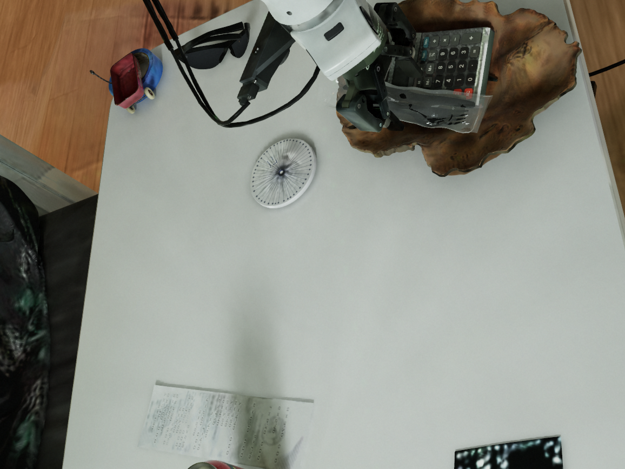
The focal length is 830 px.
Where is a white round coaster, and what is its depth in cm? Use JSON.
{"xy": [293, 164], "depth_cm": 111.1}
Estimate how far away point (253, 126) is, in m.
1.197
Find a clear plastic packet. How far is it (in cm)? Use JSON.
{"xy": [437, 114], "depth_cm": 98.4}
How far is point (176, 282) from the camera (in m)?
1.137
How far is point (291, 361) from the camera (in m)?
0.980
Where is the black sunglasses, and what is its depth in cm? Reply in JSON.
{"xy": [206, 58], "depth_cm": 131.1}
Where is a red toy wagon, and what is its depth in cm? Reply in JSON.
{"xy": [122, 83], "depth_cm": 136.6}
